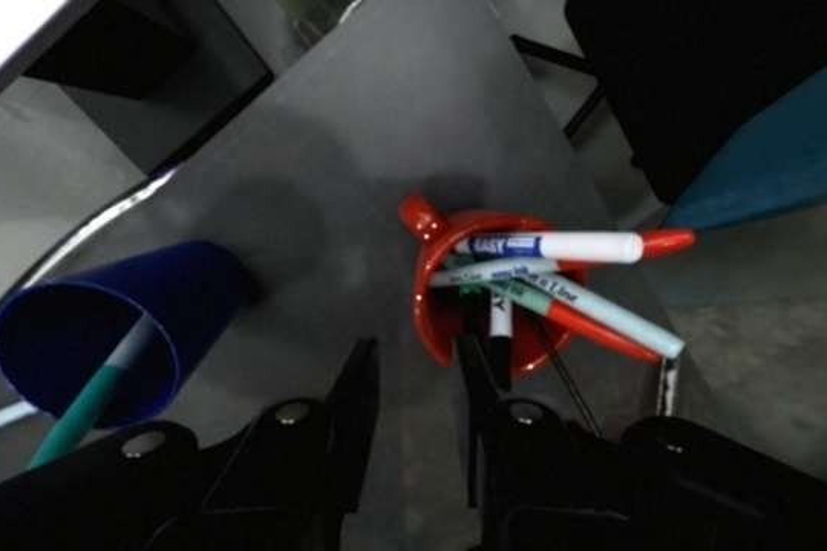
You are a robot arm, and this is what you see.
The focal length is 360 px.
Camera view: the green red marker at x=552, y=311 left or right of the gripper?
right
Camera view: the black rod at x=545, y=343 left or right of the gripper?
right
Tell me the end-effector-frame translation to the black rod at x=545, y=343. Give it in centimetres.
right: 7.0 cm, down: 3.0 cm, forward: 9.4 cm
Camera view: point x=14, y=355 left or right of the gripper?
left
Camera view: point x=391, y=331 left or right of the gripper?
left
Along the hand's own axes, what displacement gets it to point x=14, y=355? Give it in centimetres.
left: 17.9 cm, down: 2.0 cm, forward: 5.5 cm
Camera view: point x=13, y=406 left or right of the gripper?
left
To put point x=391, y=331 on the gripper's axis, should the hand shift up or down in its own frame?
down
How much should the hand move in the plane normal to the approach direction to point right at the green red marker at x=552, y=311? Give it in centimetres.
right: 7.1 cm, down: 1.0 cm
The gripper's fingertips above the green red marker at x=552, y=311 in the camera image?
no
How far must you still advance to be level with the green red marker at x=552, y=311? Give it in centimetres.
8.9 cm
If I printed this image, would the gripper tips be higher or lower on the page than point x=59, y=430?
higher
